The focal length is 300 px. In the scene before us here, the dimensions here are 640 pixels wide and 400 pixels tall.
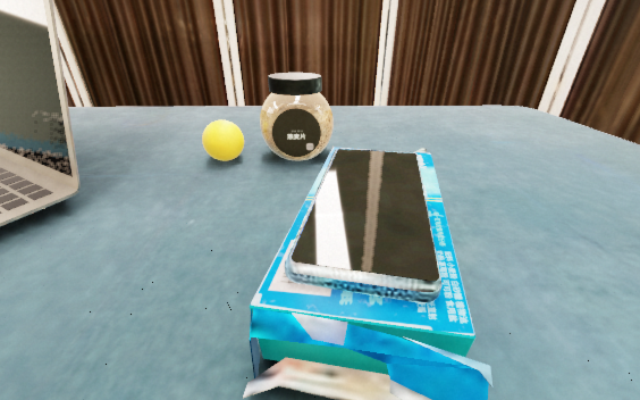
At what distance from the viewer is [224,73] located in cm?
99.1

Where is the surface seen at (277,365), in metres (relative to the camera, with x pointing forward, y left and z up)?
(0.139, 0.020, -0.079)

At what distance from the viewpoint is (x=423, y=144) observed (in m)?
0.452

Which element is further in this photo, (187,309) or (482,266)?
(482,266)

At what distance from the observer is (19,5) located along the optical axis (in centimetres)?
26.0

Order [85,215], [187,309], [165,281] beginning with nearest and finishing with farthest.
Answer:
[187,309]
[165,281]
[85,215]

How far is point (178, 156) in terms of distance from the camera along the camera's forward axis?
41.0cm

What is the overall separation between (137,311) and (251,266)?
7.3 cm

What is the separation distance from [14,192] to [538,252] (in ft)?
1.493

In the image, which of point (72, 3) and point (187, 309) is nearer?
point (187, 309)

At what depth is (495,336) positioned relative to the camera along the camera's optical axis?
0.534 ft

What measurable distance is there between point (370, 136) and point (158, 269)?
368 mm

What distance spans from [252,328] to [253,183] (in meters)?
0.230

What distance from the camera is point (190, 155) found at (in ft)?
1.358

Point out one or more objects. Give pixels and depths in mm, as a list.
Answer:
- silver laptop (15, 57): 285 mm
- black smartphone (390, 238): 158 mm
- yellow ball (222, 142): 363 mm
- jar (297, 133): 366 mm
- blue box (402, 365): 109 mm

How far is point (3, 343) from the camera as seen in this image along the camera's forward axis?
163 millimetres

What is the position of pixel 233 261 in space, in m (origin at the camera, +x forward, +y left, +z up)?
(0.221, 0.064, -0.046)

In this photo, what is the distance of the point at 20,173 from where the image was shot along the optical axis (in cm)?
31.7
